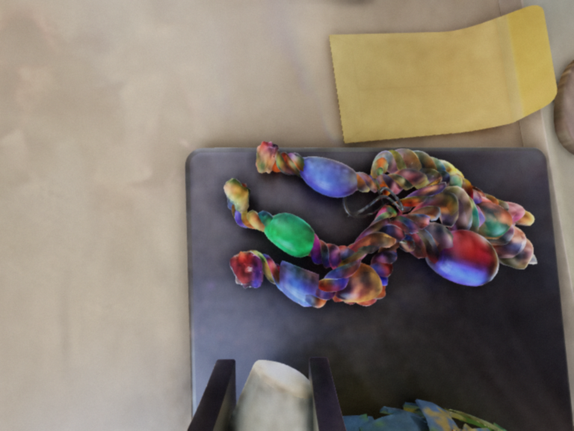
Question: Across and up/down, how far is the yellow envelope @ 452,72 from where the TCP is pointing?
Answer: Right 0.129 m, then up 0.167 m

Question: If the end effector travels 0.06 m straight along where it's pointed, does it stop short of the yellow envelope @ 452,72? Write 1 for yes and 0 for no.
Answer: 1

